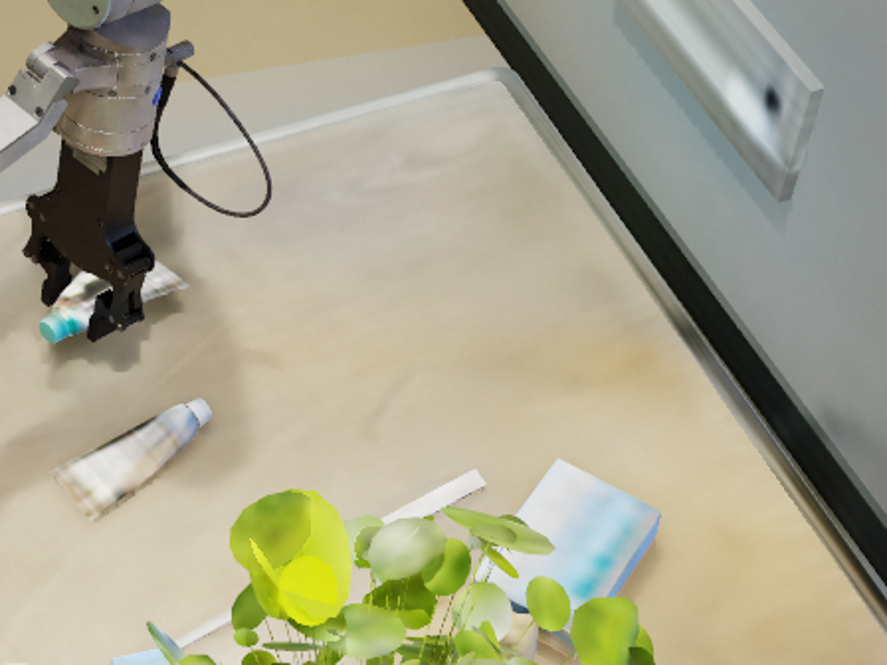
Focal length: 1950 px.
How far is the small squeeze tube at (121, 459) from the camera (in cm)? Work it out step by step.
Actual size ≈ 9.1 cm
Edges: (69, 497), (191, 409)
Size in the image = sqrt((191 - 69)^2 + (497 - 409)^2) = 150 px
Distance from the camera = focal length * actual size / size in the image = 1950 * 9.1 / 150 = 118.3 cm
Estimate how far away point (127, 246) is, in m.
1.206
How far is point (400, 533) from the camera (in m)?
0.908
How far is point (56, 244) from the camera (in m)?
1.213
